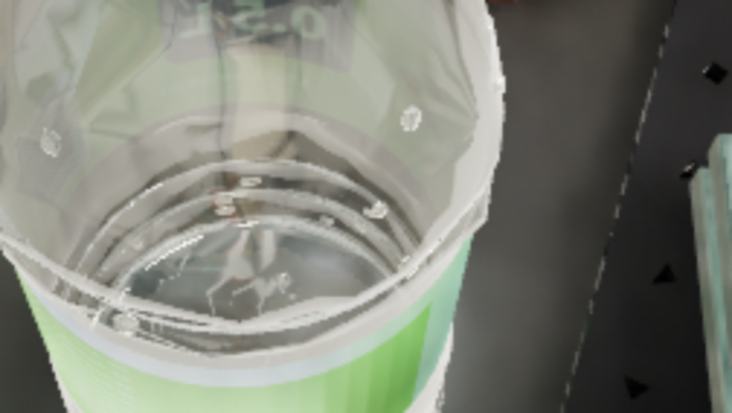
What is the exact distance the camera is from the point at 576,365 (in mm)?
316

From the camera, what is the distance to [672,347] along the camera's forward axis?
0.318 metres

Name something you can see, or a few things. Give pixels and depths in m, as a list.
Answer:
- water bottle [239, 82]: 0.159 m

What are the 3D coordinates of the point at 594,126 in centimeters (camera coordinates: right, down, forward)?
(5.2, -1.8, 35.1)

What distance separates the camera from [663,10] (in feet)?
1.193

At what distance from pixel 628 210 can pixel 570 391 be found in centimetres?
4.2

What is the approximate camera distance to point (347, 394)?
21.1 cm

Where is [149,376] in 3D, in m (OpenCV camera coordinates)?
(-0.027, 0.021, 0.200)

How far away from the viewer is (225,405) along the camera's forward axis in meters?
0.205

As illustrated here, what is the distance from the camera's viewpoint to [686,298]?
0.323m

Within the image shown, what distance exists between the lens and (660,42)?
36.0cm

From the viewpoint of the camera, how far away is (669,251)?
0.327 m
